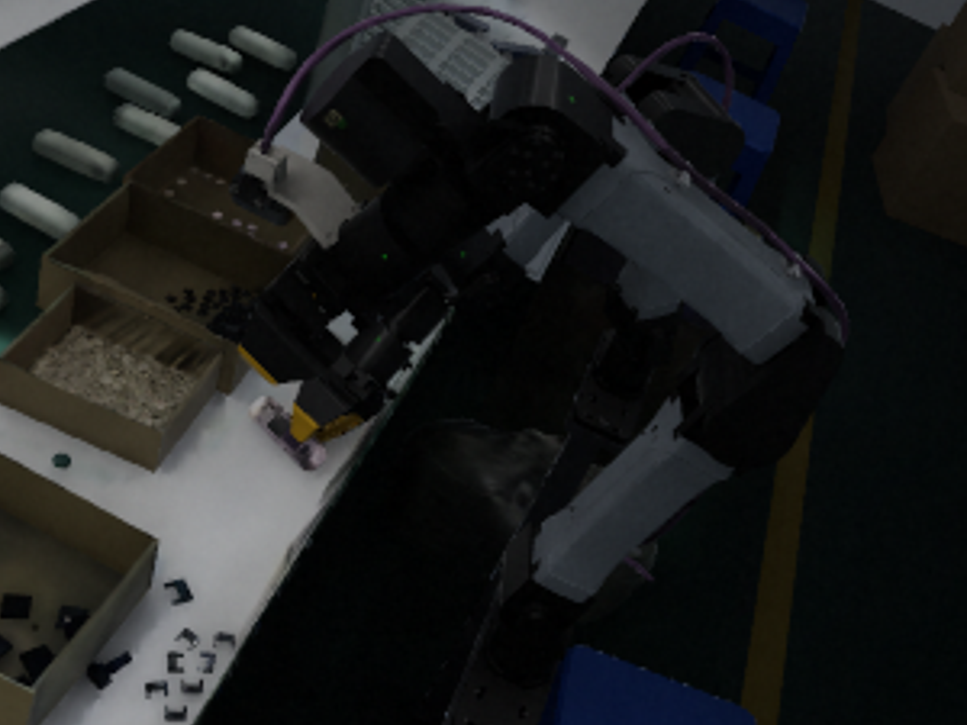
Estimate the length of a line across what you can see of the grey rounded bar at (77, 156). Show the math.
Real size: about 10.4 cm
Edge pixels: (35, 137), (118, 174)
Size in the image = sqrt((118 - 35)^2 + (174 - 137)^2) = 91 px
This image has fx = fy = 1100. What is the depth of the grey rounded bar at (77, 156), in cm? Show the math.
Distance from the camera = focal length * real size / size in the image = 1100 * 10.4 / 91 = 125.7 cm
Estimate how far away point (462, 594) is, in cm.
211.7
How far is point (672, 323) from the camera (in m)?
1.26
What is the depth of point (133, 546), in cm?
92.9
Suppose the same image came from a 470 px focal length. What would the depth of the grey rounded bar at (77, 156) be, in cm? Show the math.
Distance from the camera = focal length * real size / size in the image = 470 * 10.4 / 91 = 53.7 cm
